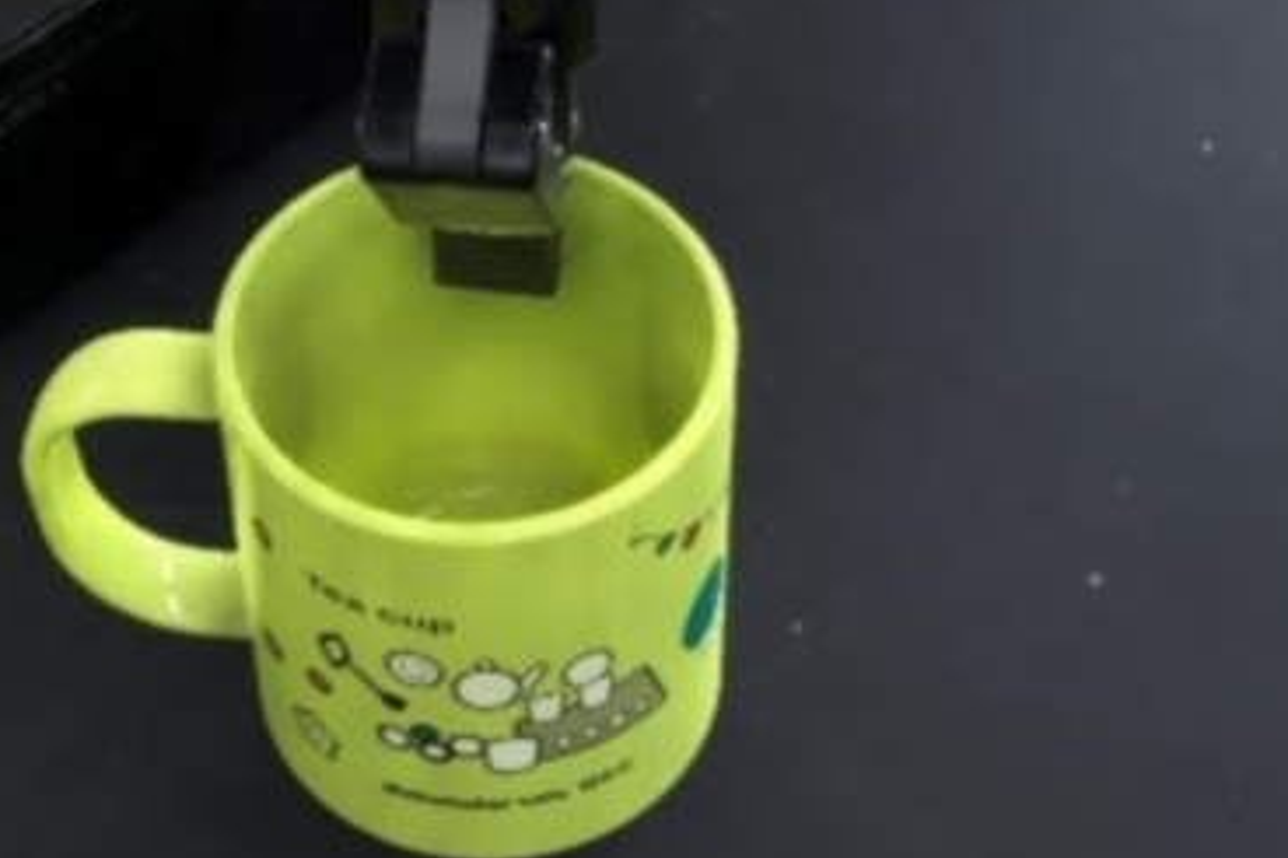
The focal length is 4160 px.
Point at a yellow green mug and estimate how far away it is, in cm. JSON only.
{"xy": [561, 639], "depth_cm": 67.7}
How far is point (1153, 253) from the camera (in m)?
0.864
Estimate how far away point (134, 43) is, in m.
0.836
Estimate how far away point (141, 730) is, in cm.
79.5
